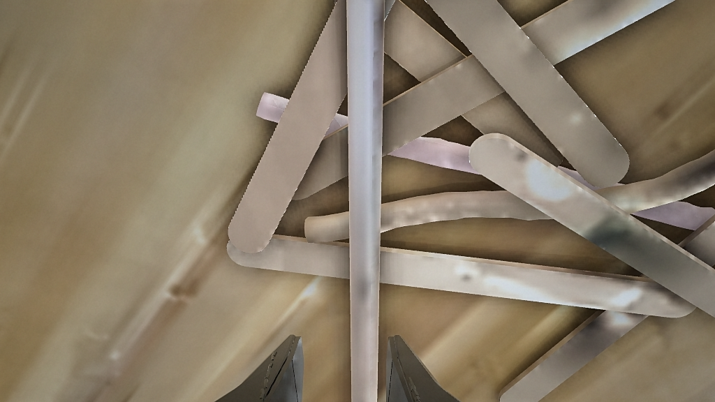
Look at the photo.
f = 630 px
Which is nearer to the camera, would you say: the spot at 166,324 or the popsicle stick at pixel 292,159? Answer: The popsicle stick at pixel 292,159.
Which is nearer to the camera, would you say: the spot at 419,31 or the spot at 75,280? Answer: The spot at 419,31.
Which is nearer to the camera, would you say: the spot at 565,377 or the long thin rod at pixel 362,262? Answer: The long thin rod at pixel 362,262.
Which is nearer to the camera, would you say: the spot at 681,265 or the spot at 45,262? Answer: The spot at 681,265.
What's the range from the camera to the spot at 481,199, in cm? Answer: 14.1 centimeters.
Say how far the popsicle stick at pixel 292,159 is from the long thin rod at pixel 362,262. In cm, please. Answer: 2.8 centimeters.
